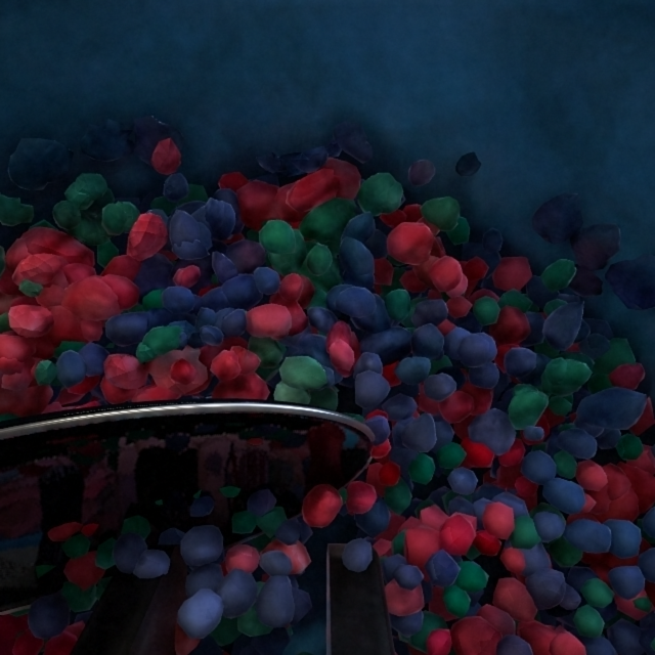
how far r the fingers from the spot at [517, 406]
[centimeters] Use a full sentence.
Distance from the claw tips to the spot at [517, 406] is estimated at 4.7 cm.
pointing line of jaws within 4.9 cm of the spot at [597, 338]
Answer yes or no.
no
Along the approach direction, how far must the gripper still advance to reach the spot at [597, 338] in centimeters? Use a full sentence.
The axial distance from the jaws to the spot at [597, 338] is 1.5 cm.
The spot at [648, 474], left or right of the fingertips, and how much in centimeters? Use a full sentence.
For the fingers to line up with the spot at [648, 474], the hand should shift 6.0 cm right.
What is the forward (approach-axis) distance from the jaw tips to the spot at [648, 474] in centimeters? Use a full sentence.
To be level with the spot at [648, 474], the gripper must still advance 1.0 cm.
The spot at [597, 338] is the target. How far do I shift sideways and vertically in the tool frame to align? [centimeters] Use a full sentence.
The in-plane displacement from the gripper axis to the spot at [597, 338] amounts to 5.2 cm right and 3.5 cm up.
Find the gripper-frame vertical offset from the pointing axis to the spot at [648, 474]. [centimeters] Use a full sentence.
In the end effector frame, the vertical misalignment between the approach axis and the spot at [648, 474] is 1.4 cm up.
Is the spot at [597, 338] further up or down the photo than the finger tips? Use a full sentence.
In the photo, the spot at [597, 338] appears further up.
